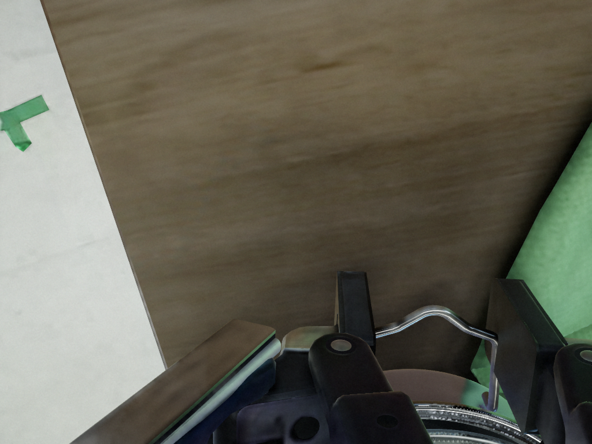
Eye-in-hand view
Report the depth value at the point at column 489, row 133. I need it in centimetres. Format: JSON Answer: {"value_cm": 18.3}
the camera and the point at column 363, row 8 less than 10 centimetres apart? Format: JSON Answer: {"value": false}
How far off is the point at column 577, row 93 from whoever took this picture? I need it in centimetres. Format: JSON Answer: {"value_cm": 17.8}
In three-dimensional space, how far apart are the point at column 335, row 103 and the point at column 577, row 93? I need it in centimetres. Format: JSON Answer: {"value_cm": 6.5}
